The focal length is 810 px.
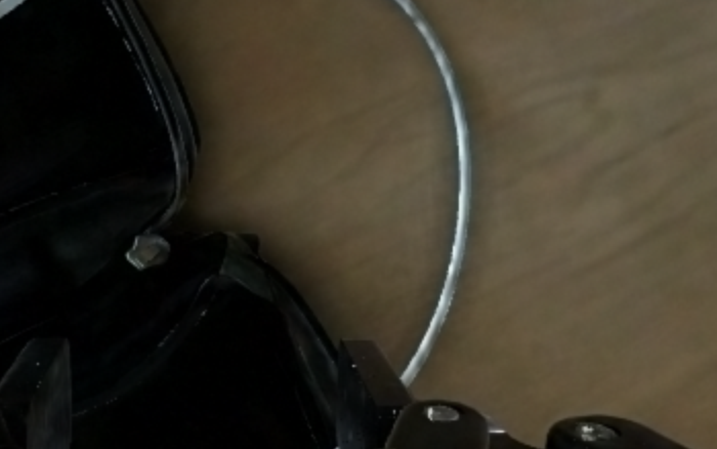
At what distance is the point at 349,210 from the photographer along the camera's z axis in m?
0.24

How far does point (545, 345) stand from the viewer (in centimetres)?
26.3

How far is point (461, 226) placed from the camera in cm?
23.8

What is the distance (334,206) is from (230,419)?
0.226 ft

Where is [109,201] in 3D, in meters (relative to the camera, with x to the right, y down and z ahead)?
(-0.070, -0.006, 0.221)

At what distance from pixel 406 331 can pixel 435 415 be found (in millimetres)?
142

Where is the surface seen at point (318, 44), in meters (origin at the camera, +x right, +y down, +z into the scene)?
(-0.012, -0.052, 0.236)

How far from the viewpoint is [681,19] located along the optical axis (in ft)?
0.83

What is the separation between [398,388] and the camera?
129 mm

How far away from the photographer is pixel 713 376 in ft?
0.90

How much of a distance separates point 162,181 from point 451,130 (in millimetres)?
86

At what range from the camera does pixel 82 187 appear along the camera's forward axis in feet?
0.71

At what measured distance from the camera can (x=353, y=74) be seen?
23.9cm

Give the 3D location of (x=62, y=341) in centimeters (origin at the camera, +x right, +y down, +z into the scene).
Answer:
(-5.4, 2.1, 14.1)

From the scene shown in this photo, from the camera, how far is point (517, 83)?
24.8 cm
